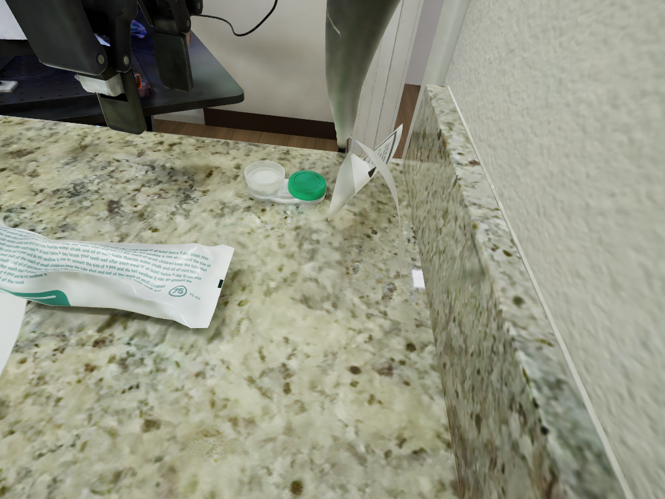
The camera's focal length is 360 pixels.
Give an estimate of the distance between the white paper at (349,184) and the white toothpaste tube at (31,263). Measure in millimetres. Just the number. 178
Report the point-to-point distance between the surface at (526,234) and the surface at (297,153). Measure in millimetres. Just the number. 234
Roughly how far is the surface at (477,469) from the surface at (490,473) in the actual scene in millimetres? Just the number. 11
Could you figure out which of the surface at (490,473) and the white toothpaste tube at (31,263) is farther away? white toothpaste tube at (31,263)
What's nearer the camera in this picture, the surface at (213,40) or the white paper at (349,184)? white paper at (349,184)
